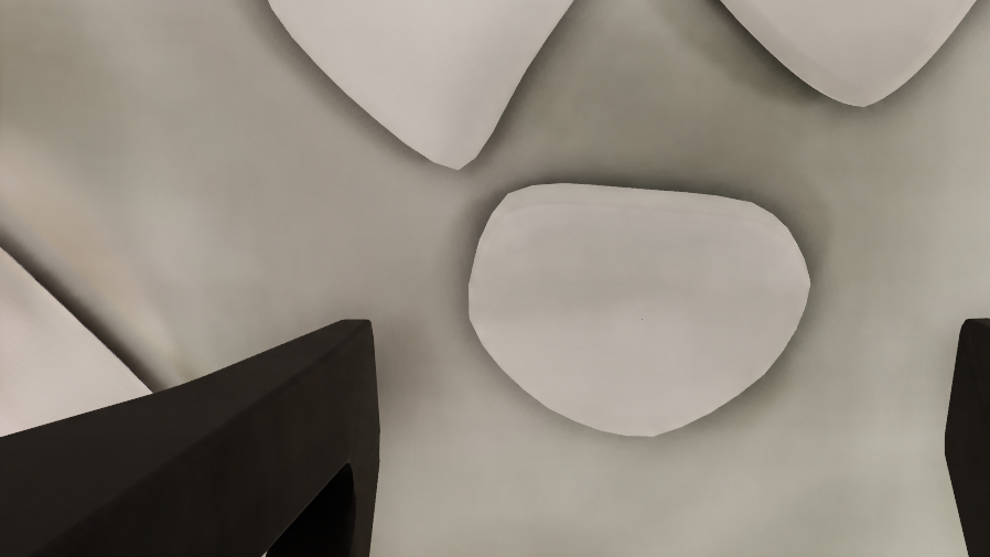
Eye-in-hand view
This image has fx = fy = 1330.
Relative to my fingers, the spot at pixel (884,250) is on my right.
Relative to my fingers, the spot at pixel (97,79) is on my left.
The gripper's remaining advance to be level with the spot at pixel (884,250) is 2.1 cm.
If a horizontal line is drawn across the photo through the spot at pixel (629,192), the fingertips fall below it.
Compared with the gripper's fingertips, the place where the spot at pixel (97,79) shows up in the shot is higher.
